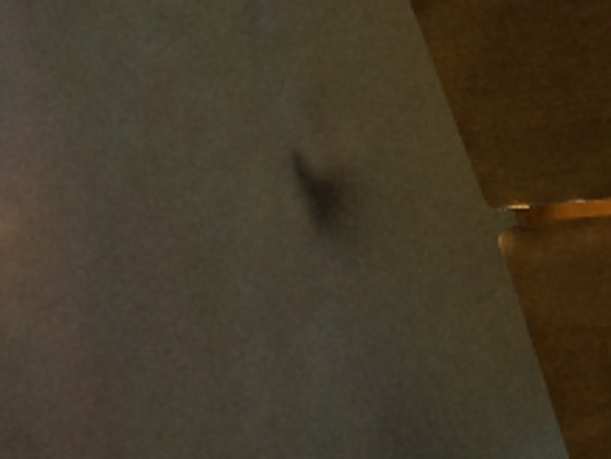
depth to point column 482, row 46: 1.73 meters.
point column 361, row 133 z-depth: 1.86 meters.
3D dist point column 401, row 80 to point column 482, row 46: 0.15 meters.
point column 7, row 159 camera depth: 1.75 meters.
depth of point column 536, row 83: 1.71 meters.
